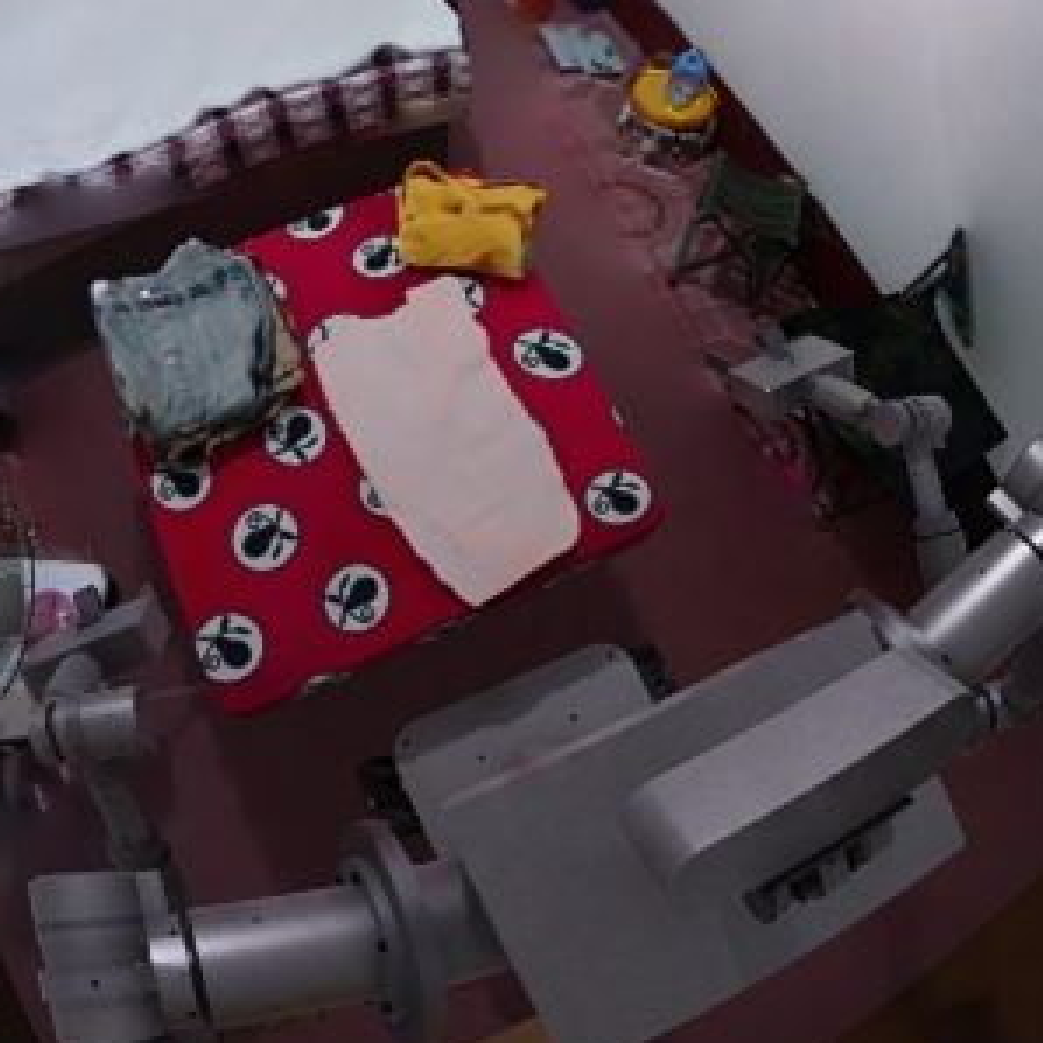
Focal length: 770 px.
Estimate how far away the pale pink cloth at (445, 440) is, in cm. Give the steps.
Physical span: about 28.4 cm
Edge pixels: (371, 482), (517, 401)
Span in the image = sqrt((517 - 371)^2 + (482 - 401)^2) = 167 px
Distance = focal length * physical span / span in the image = 770 * 28.4 / 167 = 130.9 cm
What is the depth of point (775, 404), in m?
0.918
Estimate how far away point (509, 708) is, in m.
1.405
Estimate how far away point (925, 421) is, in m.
0.814
